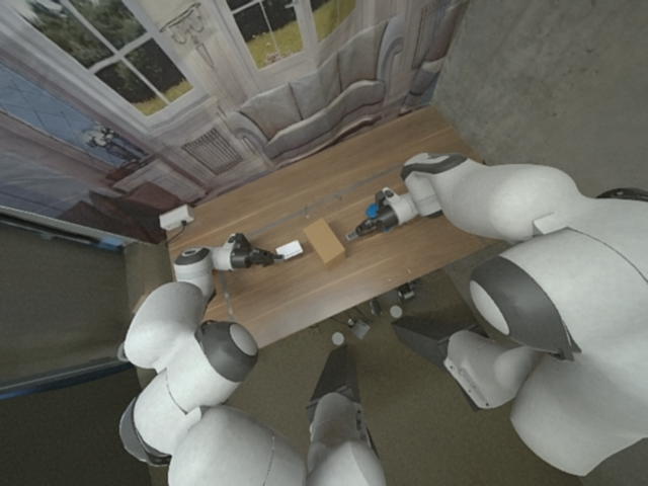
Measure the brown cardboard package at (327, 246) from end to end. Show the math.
True size ~ 19.6 cm
Edges: (312, 223), (339, 264)
Size in the image = sqrt((339 - 312)**2 + (264 - 223)**2) = 49 px
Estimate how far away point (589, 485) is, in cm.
111.1
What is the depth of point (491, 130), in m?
0.82
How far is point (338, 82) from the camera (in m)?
0.75
